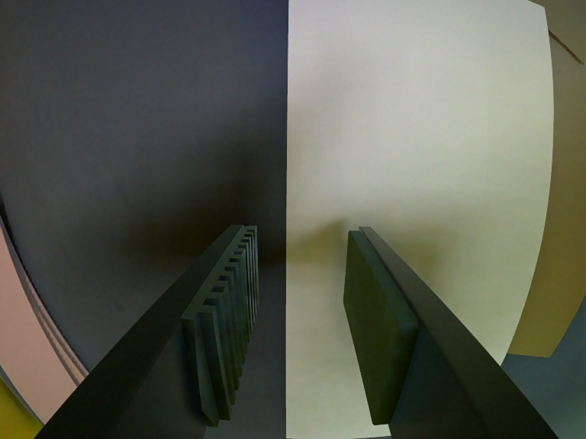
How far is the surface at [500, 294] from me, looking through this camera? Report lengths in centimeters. 10.2 cm.
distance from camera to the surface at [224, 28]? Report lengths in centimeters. 8.7 cm.
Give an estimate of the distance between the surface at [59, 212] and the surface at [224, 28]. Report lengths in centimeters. 10.6 cm.
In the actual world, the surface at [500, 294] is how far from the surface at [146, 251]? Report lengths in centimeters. 14.8 cm.
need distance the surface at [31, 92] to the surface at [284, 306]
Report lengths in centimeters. 15.4 cm.
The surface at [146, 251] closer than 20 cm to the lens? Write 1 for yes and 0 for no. 1
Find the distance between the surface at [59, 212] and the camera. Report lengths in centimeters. 10.6 cm.
